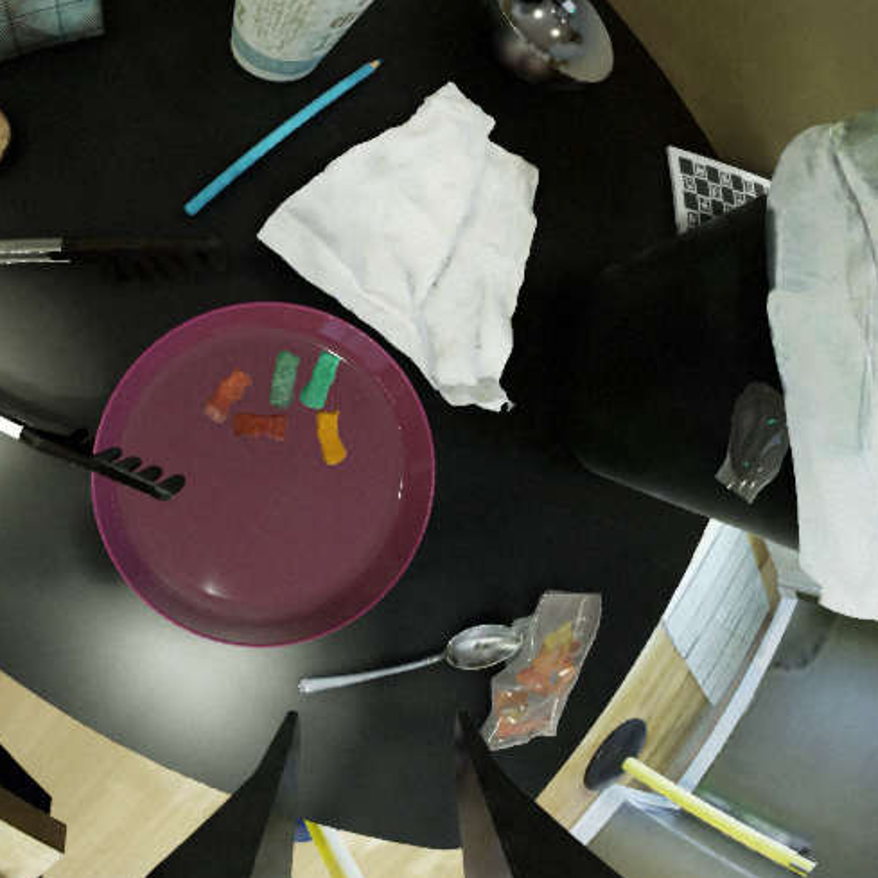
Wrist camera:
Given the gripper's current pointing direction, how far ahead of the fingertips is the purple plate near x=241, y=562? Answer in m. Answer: About 0.139 m
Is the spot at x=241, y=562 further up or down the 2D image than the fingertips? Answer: Up
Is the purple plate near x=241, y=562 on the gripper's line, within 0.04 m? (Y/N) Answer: N
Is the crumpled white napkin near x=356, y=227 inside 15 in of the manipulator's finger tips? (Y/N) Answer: Y
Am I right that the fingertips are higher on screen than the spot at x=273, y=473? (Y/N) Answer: N
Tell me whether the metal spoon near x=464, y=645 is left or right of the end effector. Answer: Right
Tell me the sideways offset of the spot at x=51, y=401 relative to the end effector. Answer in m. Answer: 0.168 m left
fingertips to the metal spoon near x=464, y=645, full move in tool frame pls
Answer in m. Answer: 0.064 m right, then 0.096 m down, then 0.195 m forward
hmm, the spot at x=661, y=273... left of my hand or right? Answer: Right
